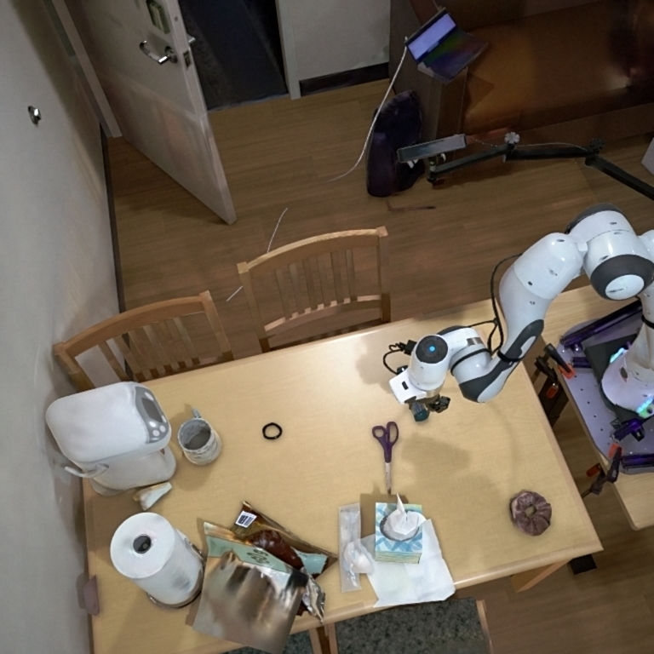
the white paper napkin near 438,583/the chair near 244,271 closer to camera	the white paper napkin
the snack bag near 243,580/the purple scissors near 383,440 closer to camera	the snack bag
the paper towel roll near 154,557/point 637,623 closer to camera	the paper towel roll near 154,557
the white kitchen appliance near 100,421/the door near 152,32 closer to camera	the white kitchen appliance
point 559,141/the tissue box near 388,548 closer to camera	the tissue box near 388,548
point 14,403/point 504,591 closer to camera	point 14,403
